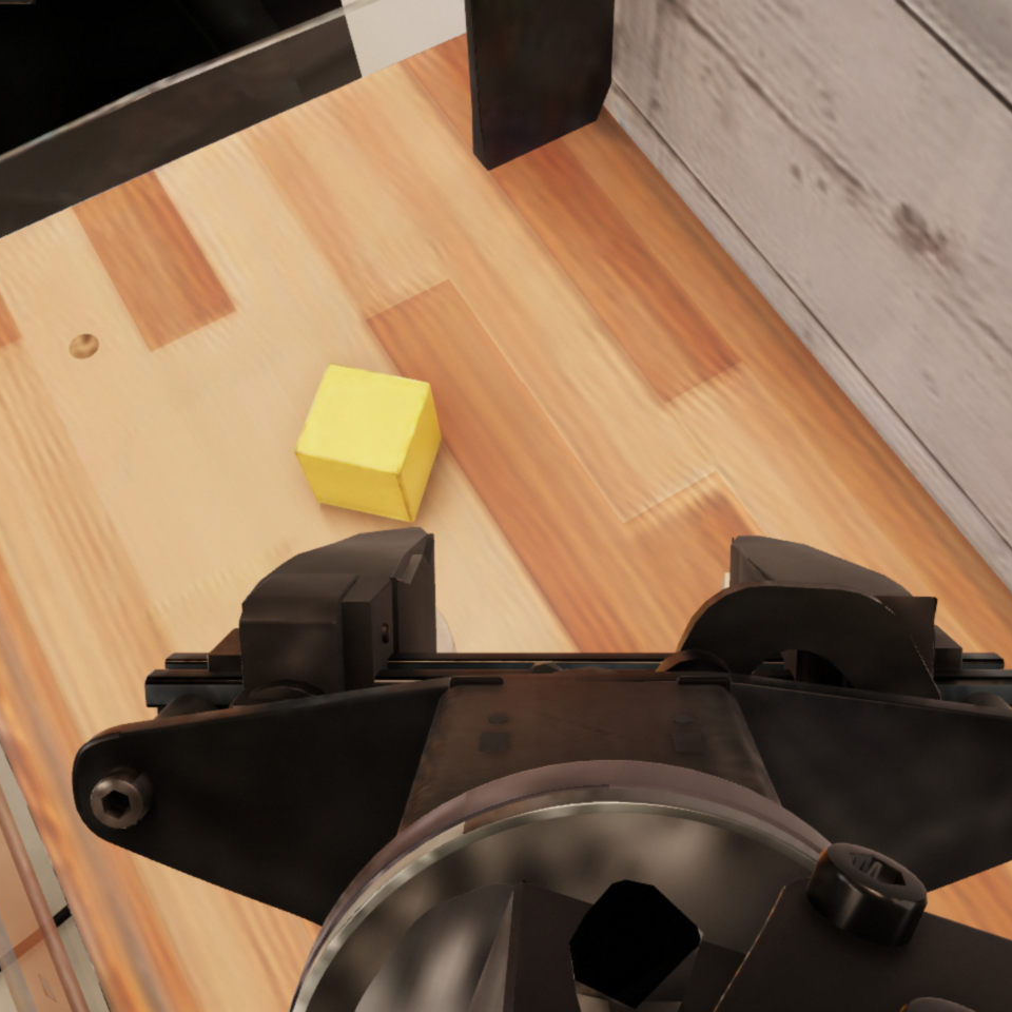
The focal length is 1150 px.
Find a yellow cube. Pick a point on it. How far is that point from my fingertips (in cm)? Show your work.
Where the fingertips would meet: at (581, 603), depth ≈ 17.7 cm
Yellow cube: at (390, 449), depth ≈ 29.5 cm
Ahead = object depth - fingertip depth = 29.5 - 17.7 = 11.8 cm
Right of the fingertips ≈ -4.7 cm
Down from the fingertips ≈ -2.9 cm
Straight-line distance = sqrt(ahead^2 + right^2 + down^2) = sqrt(11.8^2 + (-4.7)^2 + (-2.9)^2) = 13.0 cm
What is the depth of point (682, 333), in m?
0.345
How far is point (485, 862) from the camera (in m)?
0.065
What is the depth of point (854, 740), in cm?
11.2
